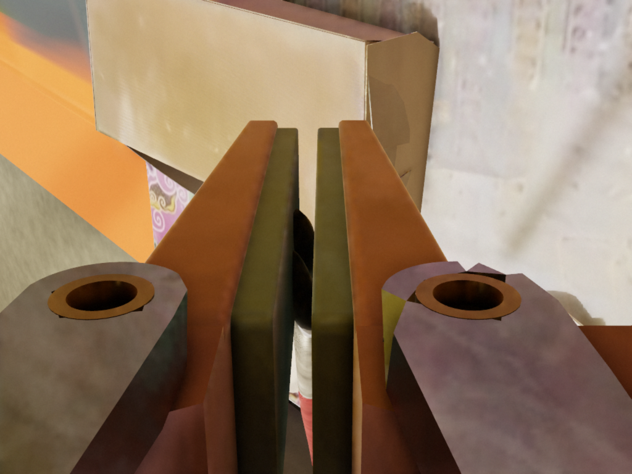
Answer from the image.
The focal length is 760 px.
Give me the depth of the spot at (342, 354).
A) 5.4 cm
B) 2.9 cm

A

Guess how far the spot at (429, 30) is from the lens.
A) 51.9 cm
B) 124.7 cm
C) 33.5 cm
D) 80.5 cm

C

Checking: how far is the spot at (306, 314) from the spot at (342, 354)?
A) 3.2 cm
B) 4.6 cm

A

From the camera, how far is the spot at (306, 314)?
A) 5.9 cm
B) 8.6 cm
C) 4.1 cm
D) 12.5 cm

B

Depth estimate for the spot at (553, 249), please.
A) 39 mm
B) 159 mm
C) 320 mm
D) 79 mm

C

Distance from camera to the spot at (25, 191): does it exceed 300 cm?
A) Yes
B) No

B

